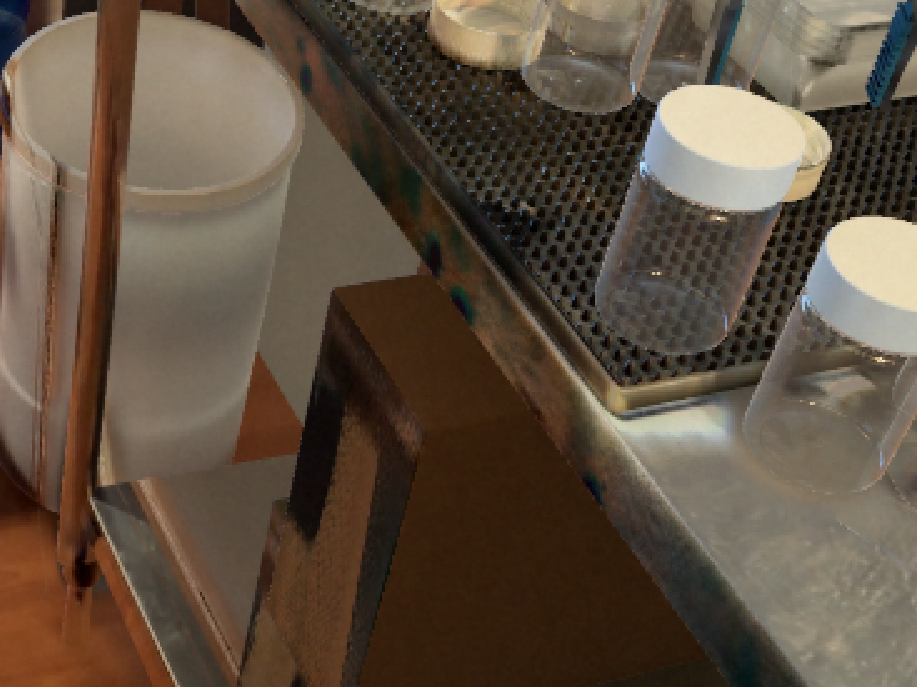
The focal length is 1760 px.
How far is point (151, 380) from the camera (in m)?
1.814
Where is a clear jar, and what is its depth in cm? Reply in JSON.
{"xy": [848, 435], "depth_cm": 70.6}
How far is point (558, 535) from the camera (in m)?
1.048
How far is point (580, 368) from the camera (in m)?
0.768
